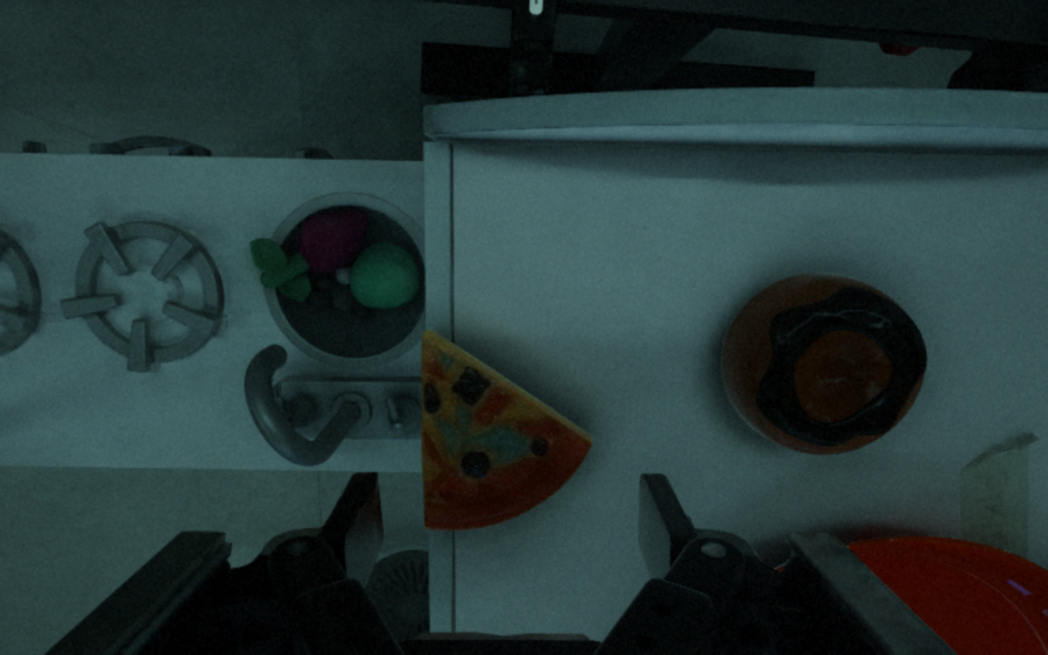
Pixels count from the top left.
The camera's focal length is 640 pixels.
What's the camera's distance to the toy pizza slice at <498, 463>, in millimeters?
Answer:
214
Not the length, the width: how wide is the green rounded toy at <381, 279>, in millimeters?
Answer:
64
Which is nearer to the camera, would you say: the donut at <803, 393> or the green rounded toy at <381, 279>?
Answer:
donut
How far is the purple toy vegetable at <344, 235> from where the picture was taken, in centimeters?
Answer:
58.0
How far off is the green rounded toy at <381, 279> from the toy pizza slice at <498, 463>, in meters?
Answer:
0.398
